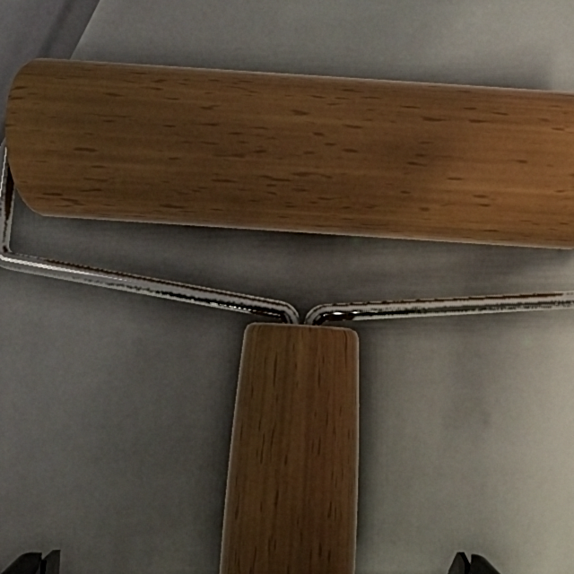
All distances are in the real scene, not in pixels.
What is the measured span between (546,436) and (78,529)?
0.100m

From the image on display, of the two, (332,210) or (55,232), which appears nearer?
(332,210)

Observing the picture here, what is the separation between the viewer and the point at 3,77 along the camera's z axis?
0.141 meters

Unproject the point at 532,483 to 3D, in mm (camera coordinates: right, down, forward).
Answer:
(51, 41, 117)

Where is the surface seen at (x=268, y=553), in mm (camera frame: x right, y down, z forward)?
(-3, 43, 90)

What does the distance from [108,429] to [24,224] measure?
1.87 inches

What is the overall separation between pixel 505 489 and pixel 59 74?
117 mm

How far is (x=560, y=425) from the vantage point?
118 mm

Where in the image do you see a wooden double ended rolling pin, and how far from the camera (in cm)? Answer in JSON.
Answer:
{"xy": [472, 169], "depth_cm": 9.4}

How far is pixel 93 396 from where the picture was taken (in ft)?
0.386

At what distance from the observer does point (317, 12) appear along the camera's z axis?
125 mm

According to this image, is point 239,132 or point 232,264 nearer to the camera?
point 239,132

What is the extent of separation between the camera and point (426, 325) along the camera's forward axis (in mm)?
119

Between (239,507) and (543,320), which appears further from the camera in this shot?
(543,320)

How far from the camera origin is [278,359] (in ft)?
0.309

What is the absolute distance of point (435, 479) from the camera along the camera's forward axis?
4.60 inches

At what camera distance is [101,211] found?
0.102m

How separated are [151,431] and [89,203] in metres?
0.049
